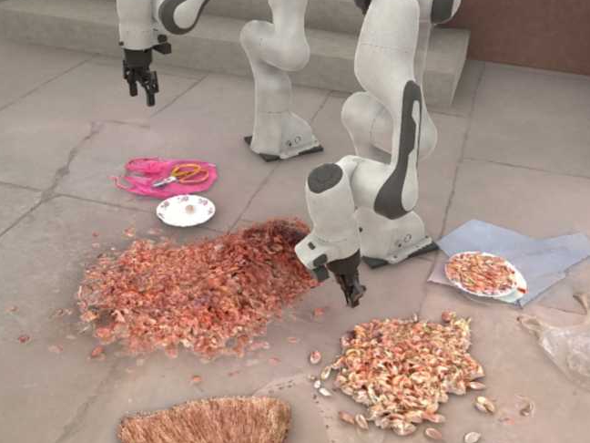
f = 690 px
(1) Depth comparison between the pink plastic bag at (x=164, y=169) and the straw broom at (x=183, y=440): which is farther?
Solution: the pink plastic bag
(2) Checking: how far is the white plate at (x=175, y=215) from my camera right now in m?
Solution: 1.85 m
(3) How far does the point at (x=178, y=415) lie from the point of view of this shot in m?
Solution: 1.24 m
